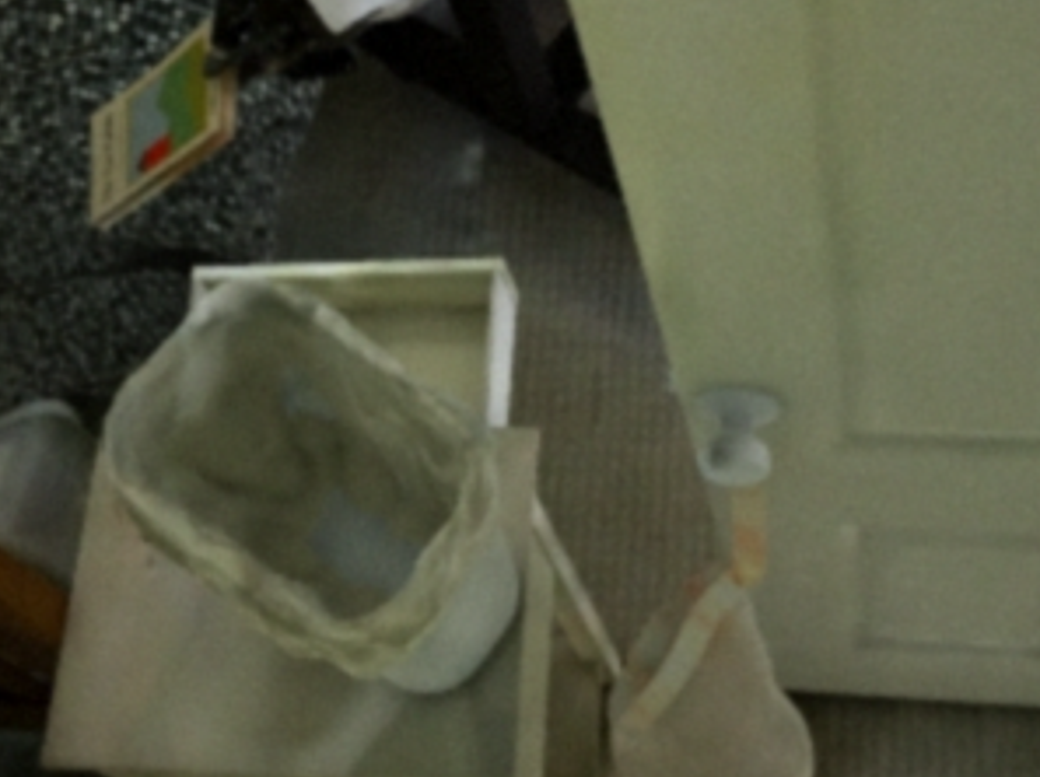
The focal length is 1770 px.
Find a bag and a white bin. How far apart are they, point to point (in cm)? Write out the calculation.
Bag: pixel (667, 698), depth ≈ 158.3 cm
White bin: pixel (362, 554), depth ≈ 148.9 cm
Difference in the image plane ≈ 30.0 cm
Depth difference = 158.3 − 148.9 = 9.4 cm
Distance = √(difference in the image plane² + depth difference²) = √(30.0² + 9.4²) = 31.4 cm
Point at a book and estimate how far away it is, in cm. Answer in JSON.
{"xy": [152, 148], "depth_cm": 145.6}
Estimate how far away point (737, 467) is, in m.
1.29
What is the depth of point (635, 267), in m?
2.33
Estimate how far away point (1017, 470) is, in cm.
138.0
